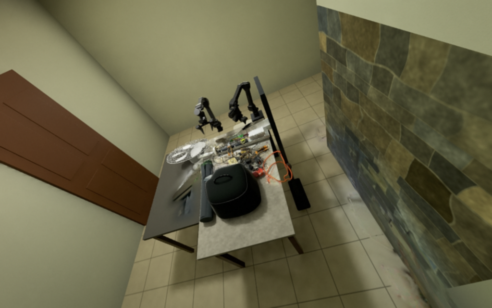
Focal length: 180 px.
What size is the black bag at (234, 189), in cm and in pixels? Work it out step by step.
Real size ≈ 38.9 cm
Opposite edges: (207, 199), (257, 182)
Size in the image = √((257 − 207)² + (199 − 182)²) = 53 px
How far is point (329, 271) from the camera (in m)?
1.467
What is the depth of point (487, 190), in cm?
56.6
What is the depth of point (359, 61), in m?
0.979
